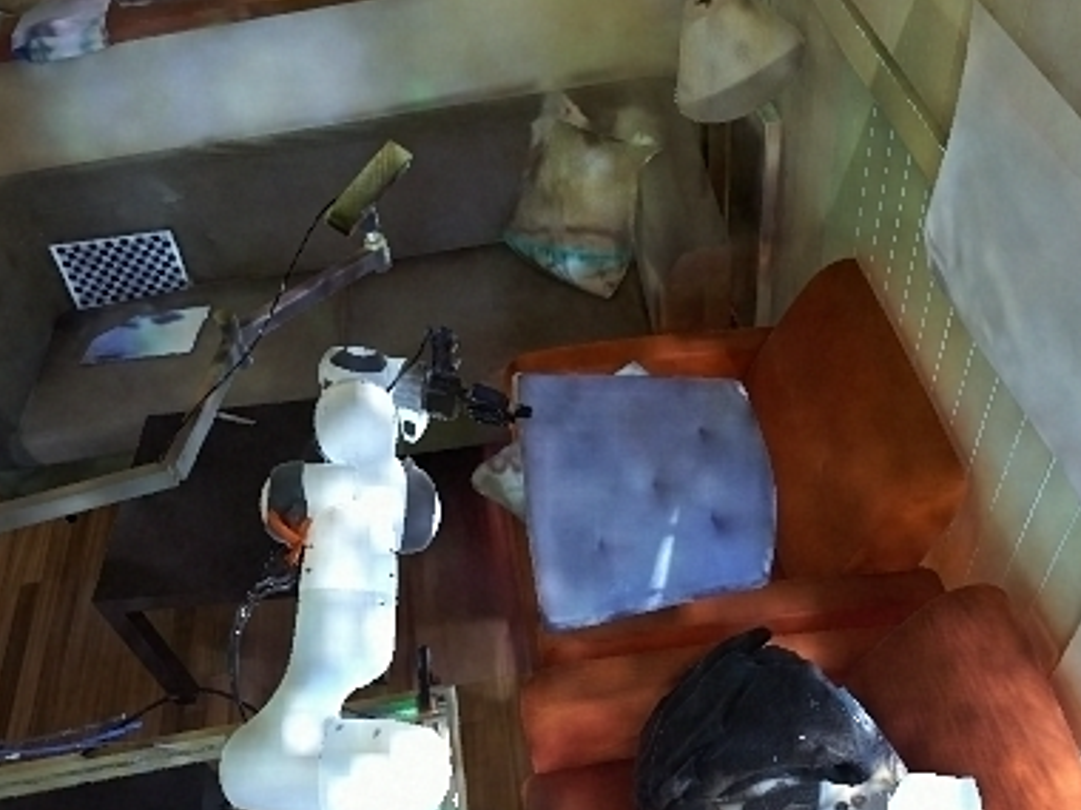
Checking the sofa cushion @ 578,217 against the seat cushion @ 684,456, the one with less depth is the seat cushion.
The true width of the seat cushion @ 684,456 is 0.41 m.
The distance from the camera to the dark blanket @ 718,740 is 1.42 m.
